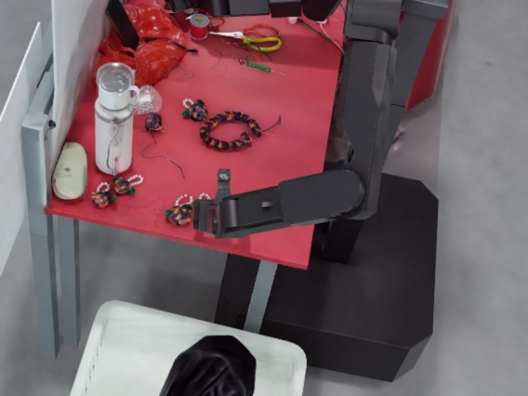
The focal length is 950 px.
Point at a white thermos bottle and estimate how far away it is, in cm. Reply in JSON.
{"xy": [114, 151], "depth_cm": 214.8}
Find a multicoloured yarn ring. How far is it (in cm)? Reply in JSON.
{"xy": [205, 138], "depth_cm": 230.6}
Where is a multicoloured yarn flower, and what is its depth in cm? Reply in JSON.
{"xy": [99, 196], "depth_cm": 214.0}
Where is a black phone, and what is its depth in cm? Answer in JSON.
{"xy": [120, 19], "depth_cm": 240.4}
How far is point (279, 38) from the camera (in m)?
2.602
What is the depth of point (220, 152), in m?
2.314
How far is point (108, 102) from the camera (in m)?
2.038
